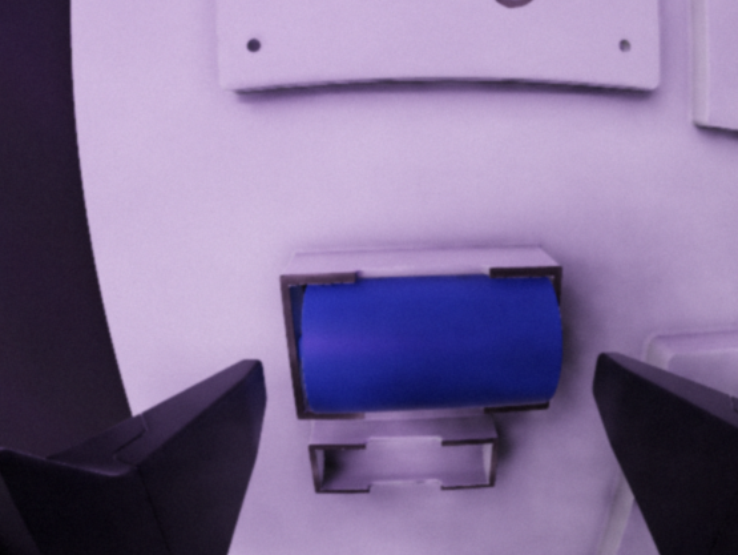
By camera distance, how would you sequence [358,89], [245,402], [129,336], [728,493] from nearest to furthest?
[728,493] < [245,402] < [358,89] < [129,336]

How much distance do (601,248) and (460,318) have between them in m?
0.05

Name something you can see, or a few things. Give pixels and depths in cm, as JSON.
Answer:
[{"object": "large blue cylinder", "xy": [515, 333], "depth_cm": 10.7}]

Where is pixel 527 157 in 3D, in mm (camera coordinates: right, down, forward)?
(41, -31, 126)

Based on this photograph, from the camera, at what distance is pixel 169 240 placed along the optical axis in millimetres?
136

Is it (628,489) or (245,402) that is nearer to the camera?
(245,402)

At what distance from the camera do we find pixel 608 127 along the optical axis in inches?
4.80

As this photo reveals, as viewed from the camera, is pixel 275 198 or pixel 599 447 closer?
pixel 275 198

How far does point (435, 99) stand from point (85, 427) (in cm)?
16.3

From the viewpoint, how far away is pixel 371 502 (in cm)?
16.1

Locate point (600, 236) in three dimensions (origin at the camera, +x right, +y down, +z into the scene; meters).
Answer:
(0.064, -0.012, 0.131)

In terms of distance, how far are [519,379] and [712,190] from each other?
3.32 inches

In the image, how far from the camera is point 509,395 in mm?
111

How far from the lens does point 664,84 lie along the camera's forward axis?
117 mm

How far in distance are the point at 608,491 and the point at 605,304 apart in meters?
0.07

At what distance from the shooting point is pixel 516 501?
0.16m

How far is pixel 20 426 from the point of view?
167 millimetres

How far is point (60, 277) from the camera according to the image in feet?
0.48
